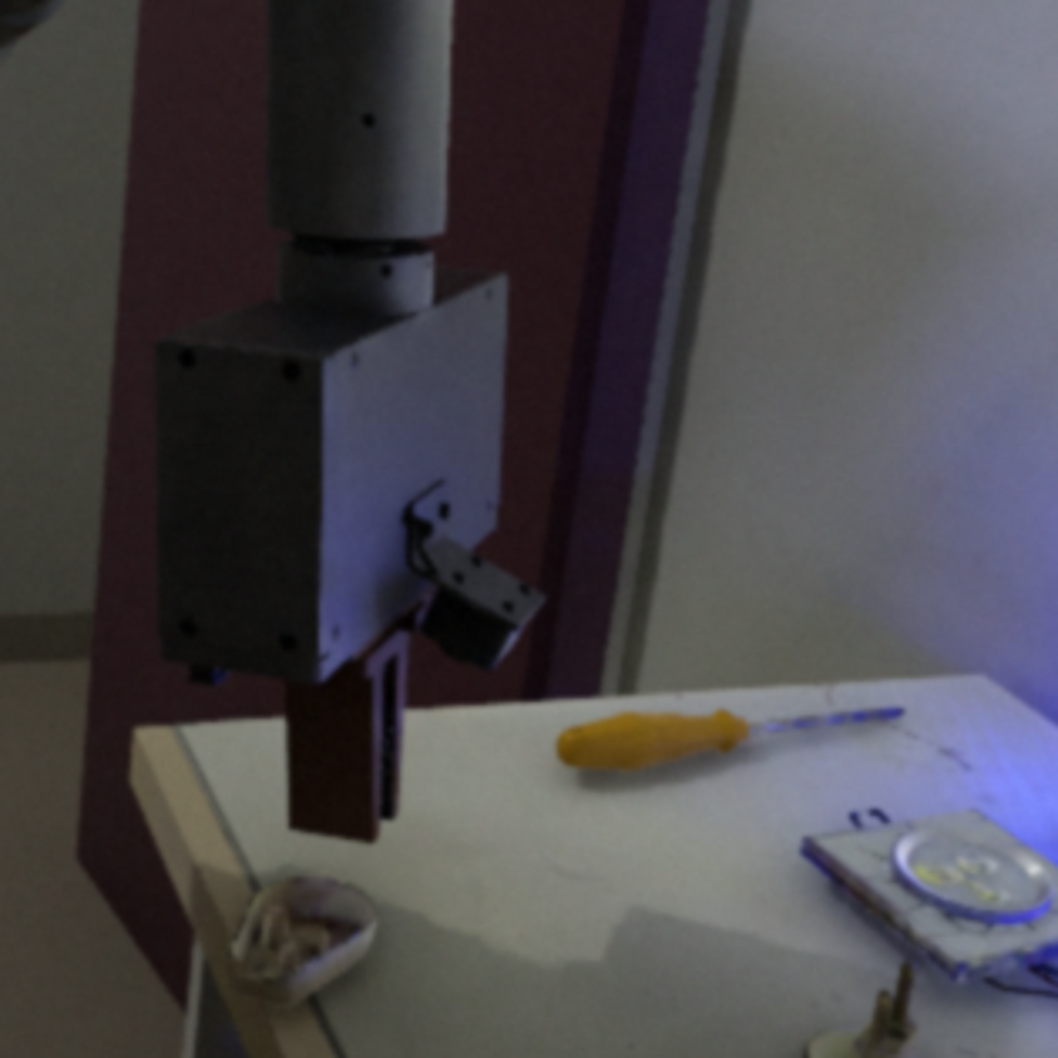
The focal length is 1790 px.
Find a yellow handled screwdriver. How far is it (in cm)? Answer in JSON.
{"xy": [670, 730], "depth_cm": 69.3}
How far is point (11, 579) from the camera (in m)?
2.366
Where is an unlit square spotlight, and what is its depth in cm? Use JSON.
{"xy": [908, 874], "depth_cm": 60.5}
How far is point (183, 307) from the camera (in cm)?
164.7
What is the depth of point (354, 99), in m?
0.454
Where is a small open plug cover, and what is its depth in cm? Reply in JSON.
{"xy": [293, 958], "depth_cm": 52.3}
